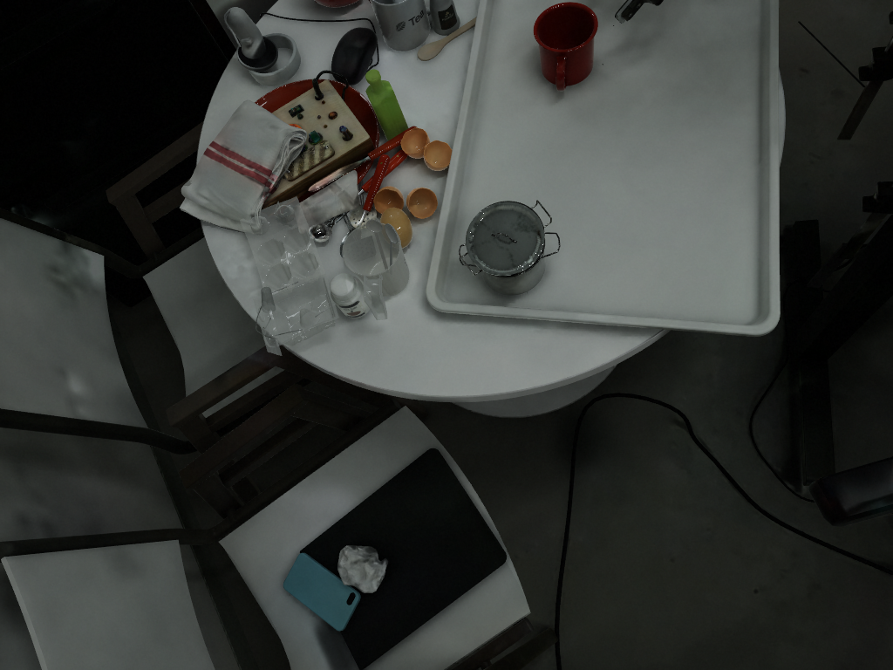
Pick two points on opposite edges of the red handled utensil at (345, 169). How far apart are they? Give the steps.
Actual span ~ 16.5 cm
Opposite edges: (308, 191), (402, 137)
Span in pixels = sqrt((402 - 308)**2 + (191 - 137)**2) = 108 px
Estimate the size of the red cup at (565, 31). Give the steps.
Actual span ~ 11.4 cm
Opposite edges: (560, 3), (577, 83)
Span in pixels = sqrt((577 - 560)**2 + (83 - 3)**2) = 82 px
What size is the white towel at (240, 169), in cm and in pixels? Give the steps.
Actual span ~ 19.7 cm
Opposite edges: (207, 222), (275, 116)
Span in pixels = sqrt((275 - 207)**2 + (222 - 116)**2) = 126 px
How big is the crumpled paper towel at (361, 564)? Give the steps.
Actual span ~ 7.2 cm
Opposite edges: (353, 586), (369, 546)
Span in pixels = sqrt((369 - 353)**2 + (586 - 546)**2) = 43 px
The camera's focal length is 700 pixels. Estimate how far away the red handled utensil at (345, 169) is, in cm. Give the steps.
Distance = focal length * actual span / span in pixels = 700 * 16.5 / 108 = 106.9 cm
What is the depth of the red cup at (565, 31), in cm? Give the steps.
Distance = focal length * actual span / span in pixels = 700 * 11.4 / 82 = 97.3 cm
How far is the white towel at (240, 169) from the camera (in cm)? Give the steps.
Distance = focal length * actual span / span in pixels = 700 * 19.7 / 126 = 109.4 cm
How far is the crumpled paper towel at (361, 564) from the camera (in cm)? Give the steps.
Distance = focal length * actual span / span in pixels = 700 * 7.2 / 43 = 117.2 cm
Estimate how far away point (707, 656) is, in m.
1.404
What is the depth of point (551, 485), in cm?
158.0
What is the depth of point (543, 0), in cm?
113.7
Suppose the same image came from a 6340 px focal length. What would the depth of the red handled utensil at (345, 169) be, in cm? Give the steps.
Distance = focal length * actual span / span in pixels = 6340 * 16.5 / 108 = 968.6 cm
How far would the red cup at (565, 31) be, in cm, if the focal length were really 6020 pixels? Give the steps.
Distance = focal length * actual span / span in pixels = 6020 * 11.4 / 82 = 836.9 cm
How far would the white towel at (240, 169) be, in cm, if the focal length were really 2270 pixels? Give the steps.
Distance = focal length * actual span / span in pixels = 2270 * 19.7 / 126 = 354.9 cm
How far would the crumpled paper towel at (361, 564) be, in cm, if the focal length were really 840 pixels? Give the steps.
Distance = focal length * actual span / span in pixels = 840 * 7.2 / 43 = 140.7 cm
